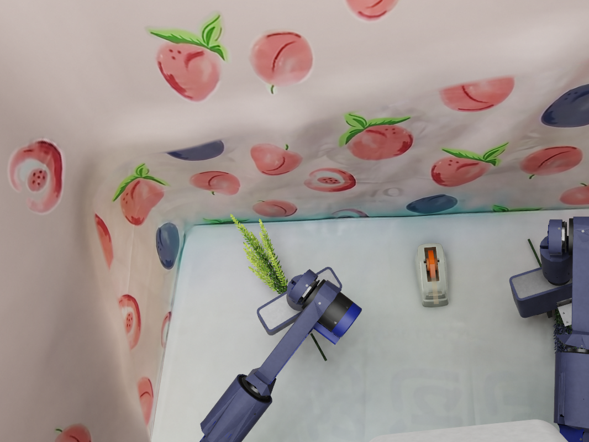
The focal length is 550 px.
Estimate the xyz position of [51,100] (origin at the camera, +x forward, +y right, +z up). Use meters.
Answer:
(0.799, -0.345, 0.171)

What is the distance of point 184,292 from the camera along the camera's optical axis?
4.043ft

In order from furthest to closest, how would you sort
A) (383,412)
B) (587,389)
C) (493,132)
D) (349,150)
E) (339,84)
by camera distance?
(383,412) → (349,150) → (493,132) → (339,84) → (587,389)

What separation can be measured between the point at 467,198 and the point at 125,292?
0.69 metres

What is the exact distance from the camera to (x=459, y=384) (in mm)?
1014

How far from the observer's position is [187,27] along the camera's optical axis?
0.73 meters

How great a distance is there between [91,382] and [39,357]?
5.68 inches

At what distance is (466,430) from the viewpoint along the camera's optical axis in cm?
28.8

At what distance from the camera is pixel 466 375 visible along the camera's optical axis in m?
1.02

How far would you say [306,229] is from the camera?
124.2 centimetres

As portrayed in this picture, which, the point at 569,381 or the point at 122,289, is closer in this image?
the point at 569,381

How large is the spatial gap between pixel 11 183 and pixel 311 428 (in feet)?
2.19

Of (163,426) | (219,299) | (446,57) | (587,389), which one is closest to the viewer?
(587,389)

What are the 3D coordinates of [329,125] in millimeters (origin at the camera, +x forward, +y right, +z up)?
(866, 55, 151)

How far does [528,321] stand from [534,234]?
0.19m

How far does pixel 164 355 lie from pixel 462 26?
86.3cm

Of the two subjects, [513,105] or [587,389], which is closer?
[587,389]

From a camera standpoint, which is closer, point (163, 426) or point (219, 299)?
point (163, 426)

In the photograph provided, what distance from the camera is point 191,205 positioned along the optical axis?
47.36 inches

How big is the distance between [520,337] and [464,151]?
388 millimetres

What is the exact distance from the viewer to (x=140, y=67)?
2.641 feet

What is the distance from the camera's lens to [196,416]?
109.4cm

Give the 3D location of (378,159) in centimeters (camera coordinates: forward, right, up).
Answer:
(96.6, 14.9, 10.7)
